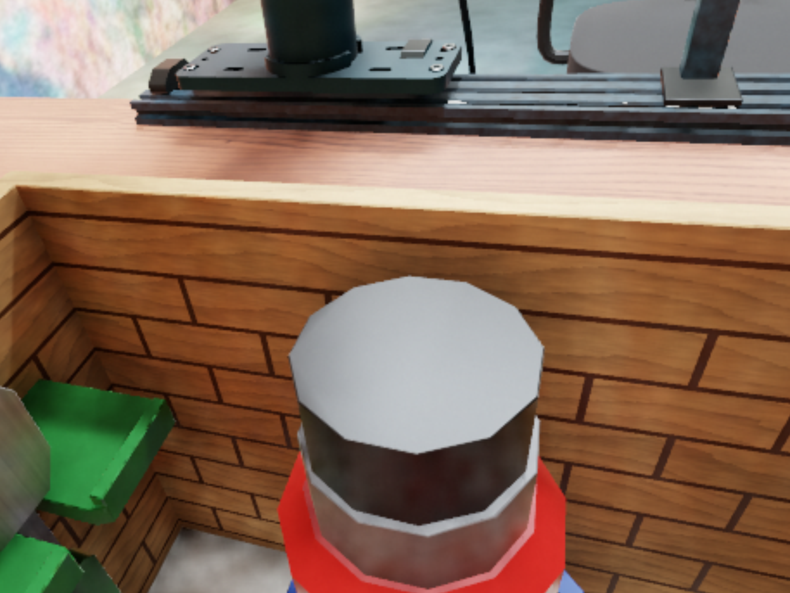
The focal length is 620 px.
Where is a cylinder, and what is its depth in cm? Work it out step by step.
Position in the image: (431, 358)
Endpoints: (400, 278), (450, 518)
Span in pixels = sqrt((450 - 400)^2 + (518 - 278)^2) = 245 px
True span ≈ 3.4 cm
Depth = focal length * true span / span in pixels = 620 * 3.4 / 245 = 8.6 cm
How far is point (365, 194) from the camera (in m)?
0.105
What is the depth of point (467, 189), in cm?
36.5
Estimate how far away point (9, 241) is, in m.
0.126
